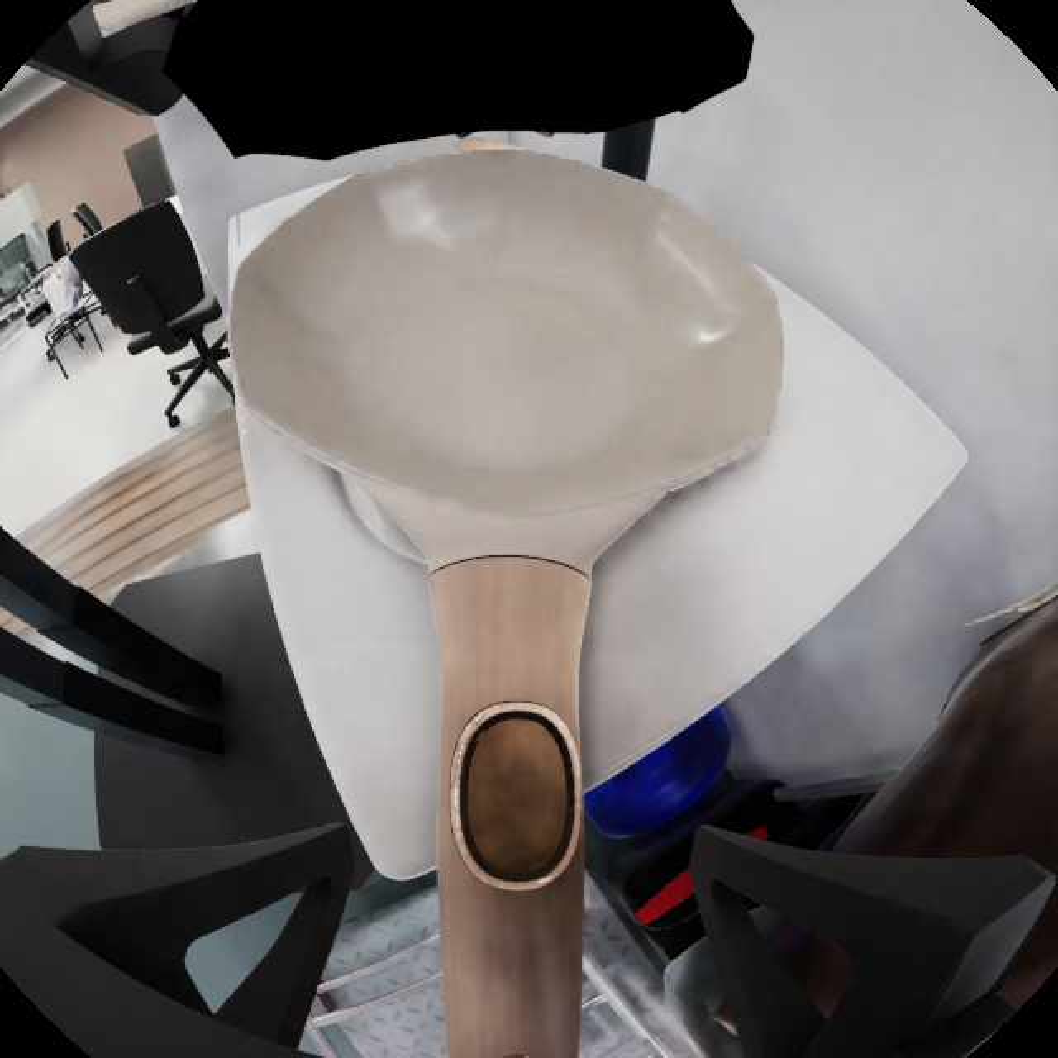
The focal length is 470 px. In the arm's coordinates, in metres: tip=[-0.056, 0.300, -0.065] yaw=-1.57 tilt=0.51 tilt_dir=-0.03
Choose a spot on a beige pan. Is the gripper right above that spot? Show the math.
Beige pan: at (514, 450)
Where the gripper would land: (521, 850)
Offset right in the picture ≈ -0.005 m
Offset up in the picture ≈ 0.195 m
Picture right, in the arm's axes = (cos(yaw), sin(yaw)) = (cos(-1.57), sin(-1.57)) = (0.001, -1.000)
Picture up, in the arm's axes = (-sin(yaw), cos(yaw)) = (1.000, 0.001)
Move = offset right * picture right + offset up * picture up = -0.005 * (0.001, -1.000) + 0.195 * (1.000, 0.001) = (0.195, 0.005) m
Target = tip + move = (-0.056, 0.300) + (0.195, 0.005) = (0.139, 0.305) m
Length of the move = sqrt(0.195^2 + 0.005^2) = 0.195 m
Lined up (within 0.02 m)? 0.195 >= 0.02, so no
